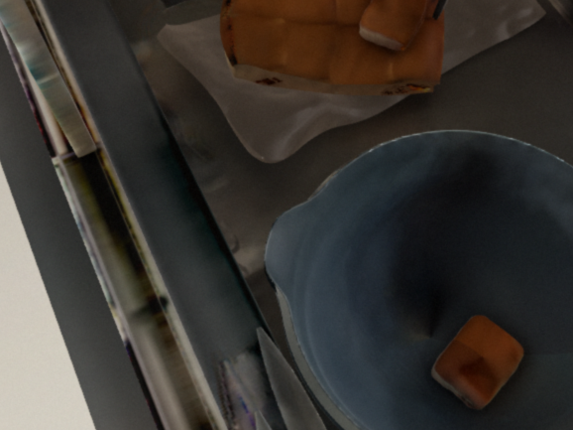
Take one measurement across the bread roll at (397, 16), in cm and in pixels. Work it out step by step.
Actual size ≈ 6.8 cm
Edges: (370, 3), (419, 27)
Size in the image = sqrt((419 - 370)^2 + (27 - 3)^2) = 55 px
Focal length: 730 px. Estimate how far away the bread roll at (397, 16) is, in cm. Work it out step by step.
Depth = focal length * actual size / size in the image = 730 * 6.8 / 55 = 90.3 cm
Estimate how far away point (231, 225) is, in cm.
92.0
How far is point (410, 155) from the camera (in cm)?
74.0
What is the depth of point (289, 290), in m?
0.679
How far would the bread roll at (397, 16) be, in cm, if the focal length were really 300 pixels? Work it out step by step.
Depth = focal length * actual size / size in the image = 300 * 6.8 / 55 = 37.1 cm
